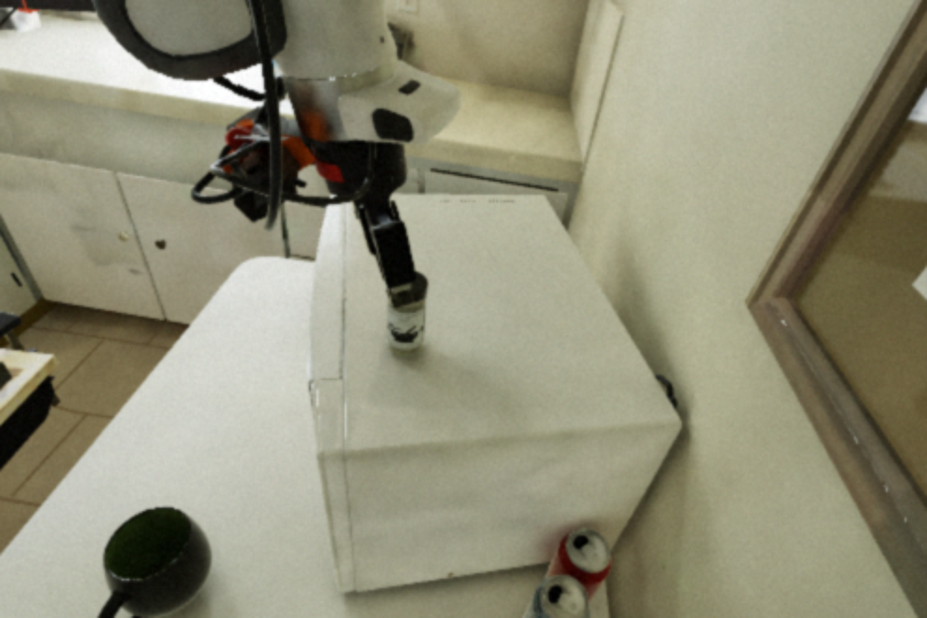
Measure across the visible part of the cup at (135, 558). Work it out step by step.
True size ≈ 11.6 cm
Edges: (118, 526), (166, 613)
Size in the image = √((166 − 118)² + (613 − 526)²) = 99 px
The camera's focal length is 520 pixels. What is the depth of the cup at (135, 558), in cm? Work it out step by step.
Depth = focal length × true size ÷ size in the image = 520 × 11.6 ÷ 99 = 60.9 cm
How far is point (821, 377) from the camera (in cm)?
34.1
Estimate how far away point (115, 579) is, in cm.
55.7
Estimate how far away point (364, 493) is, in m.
0.521
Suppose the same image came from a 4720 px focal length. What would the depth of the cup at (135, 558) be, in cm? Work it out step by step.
Depth = focal length × true size ÷ size in the image = 4720 × 11.6 ÷ 99 = 553.1 cm
